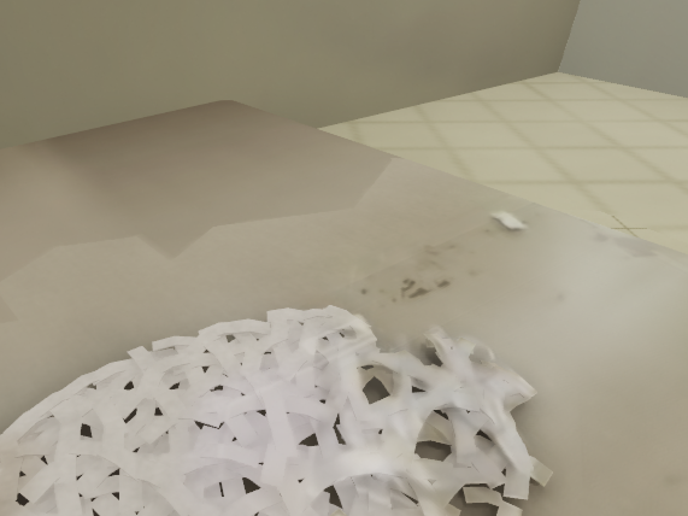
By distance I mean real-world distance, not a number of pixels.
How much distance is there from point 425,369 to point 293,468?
62 mm

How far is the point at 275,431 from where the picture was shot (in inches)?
5.52

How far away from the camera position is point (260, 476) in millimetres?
128

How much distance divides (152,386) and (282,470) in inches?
2.10

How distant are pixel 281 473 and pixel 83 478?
5.5cm

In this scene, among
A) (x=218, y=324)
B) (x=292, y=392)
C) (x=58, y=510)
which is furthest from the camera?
(x=218, y=324)

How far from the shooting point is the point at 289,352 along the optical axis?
17.6cm

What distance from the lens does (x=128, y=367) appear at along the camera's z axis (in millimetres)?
165

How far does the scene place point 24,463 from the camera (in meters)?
0.129

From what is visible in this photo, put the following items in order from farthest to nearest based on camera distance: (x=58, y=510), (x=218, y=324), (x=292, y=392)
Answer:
(x=218, y=324) > (x=292, y=392) > (x=58, y=510)

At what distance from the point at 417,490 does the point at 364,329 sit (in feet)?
0.231

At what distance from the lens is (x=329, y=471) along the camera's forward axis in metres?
0.134

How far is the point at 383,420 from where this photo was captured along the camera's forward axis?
0.154 meters

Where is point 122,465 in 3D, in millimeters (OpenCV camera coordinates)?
(-60, 55, 127)

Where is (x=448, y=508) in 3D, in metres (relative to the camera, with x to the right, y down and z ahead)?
(0.028, 0.068, 0.139)

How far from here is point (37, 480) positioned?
0.123 metres

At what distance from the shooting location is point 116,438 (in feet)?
0.444

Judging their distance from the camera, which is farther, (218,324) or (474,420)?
(218,324)

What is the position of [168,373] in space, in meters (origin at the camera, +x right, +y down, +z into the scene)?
(-0.061, 0.038, 0.168)

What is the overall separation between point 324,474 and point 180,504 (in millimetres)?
39

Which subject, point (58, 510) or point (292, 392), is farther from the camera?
point (292, 392)
